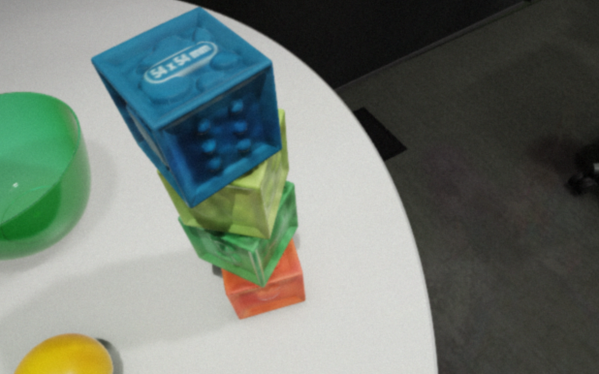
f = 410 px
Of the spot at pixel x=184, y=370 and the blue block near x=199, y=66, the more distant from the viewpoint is the spot at pixel x=184, y=370.
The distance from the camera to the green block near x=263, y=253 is 26.1 cm.
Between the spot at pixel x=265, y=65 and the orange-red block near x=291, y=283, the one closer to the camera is the spot at pixel x=265, y=65.
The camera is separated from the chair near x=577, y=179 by 120.8 cm.
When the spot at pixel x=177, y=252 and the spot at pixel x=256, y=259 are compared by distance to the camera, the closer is the spot at pixel x=256, y=259.
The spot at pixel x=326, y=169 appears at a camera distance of 40.2 cm.
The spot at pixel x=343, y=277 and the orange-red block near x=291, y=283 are 5.6 cm apart.
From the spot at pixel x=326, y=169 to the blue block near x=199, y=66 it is 24.8 cm.
